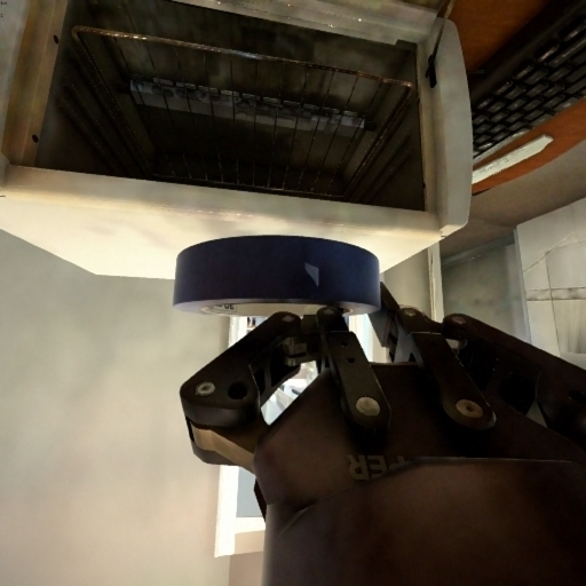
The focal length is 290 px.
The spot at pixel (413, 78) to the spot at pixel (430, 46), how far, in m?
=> 0.02 m
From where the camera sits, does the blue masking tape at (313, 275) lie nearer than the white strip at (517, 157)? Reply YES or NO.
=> YES
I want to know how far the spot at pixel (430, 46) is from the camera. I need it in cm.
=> 23 cm
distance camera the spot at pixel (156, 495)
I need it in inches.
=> 59 in
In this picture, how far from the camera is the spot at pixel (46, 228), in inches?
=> 9 in
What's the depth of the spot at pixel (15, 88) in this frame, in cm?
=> 17 cm
